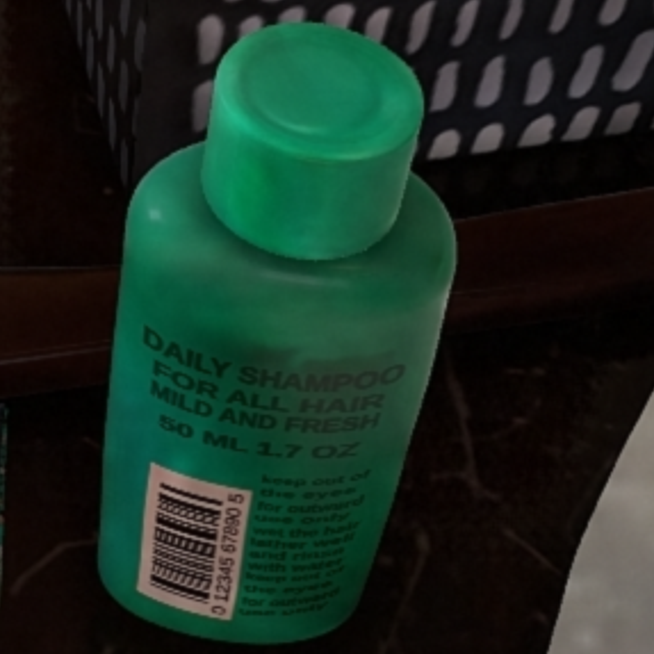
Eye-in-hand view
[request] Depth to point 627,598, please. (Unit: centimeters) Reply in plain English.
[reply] The camera is 24.8 cm from point 627,598.
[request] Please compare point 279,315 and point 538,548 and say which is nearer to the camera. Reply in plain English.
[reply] It's point 279,315.
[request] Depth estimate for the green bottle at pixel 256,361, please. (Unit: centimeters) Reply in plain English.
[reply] Estimated at 19.6 cm.
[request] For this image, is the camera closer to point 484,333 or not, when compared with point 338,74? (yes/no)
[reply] no
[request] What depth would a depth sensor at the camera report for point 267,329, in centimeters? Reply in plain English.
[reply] Around 19.1 cm.
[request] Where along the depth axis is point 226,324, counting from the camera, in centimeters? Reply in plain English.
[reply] Close to 19.2 cm.
